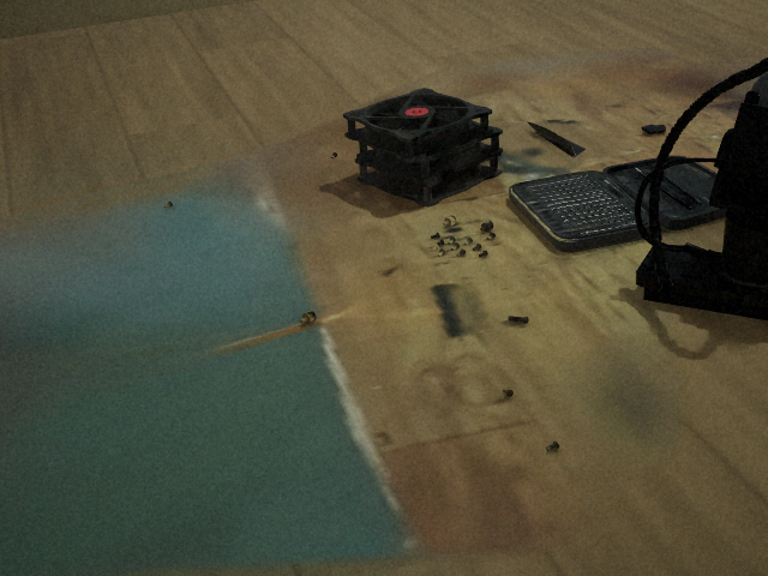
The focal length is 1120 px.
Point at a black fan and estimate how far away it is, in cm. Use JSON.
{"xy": [433, 131], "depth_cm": 118.4}
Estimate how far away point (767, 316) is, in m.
0.949
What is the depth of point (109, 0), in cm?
219.6
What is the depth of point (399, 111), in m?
1.292
